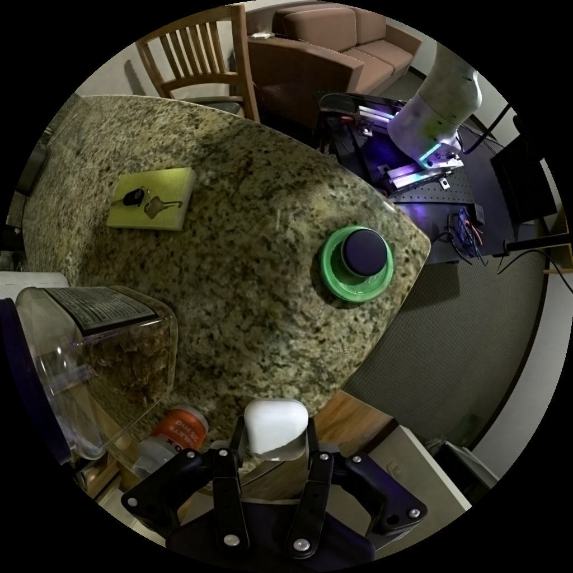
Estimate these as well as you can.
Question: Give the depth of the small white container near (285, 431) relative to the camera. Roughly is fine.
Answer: 11 centimetres

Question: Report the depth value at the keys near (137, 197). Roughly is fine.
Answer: 16 centimetres

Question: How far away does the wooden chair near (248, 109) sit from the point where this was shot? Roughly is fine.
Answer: 59 centimetres

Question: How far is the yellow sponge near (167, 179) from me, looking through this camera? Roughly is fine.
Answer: 16 centimetres

